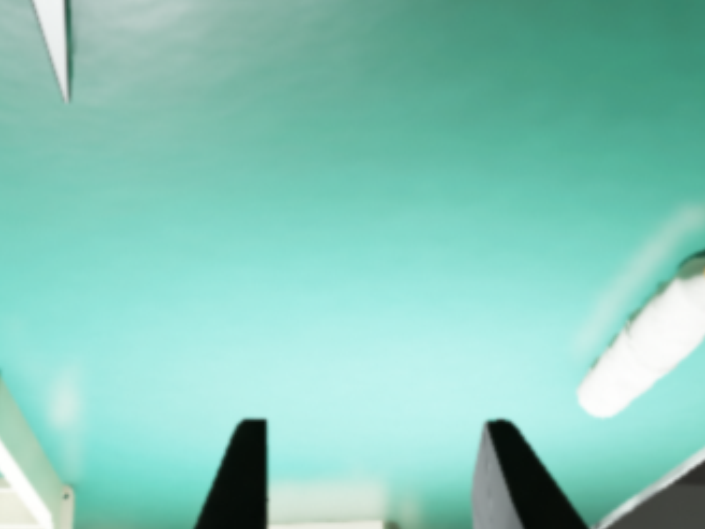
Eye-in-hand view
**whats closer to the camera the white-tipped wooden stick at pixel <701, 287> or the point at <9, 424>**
white-tipped wooden stick at pixel <701, 287>

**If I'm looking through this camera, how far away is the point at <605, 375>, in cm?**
28.3

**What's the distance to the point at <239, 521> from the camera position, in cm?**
11.0

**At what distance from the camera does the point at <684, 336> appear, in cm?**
24.9

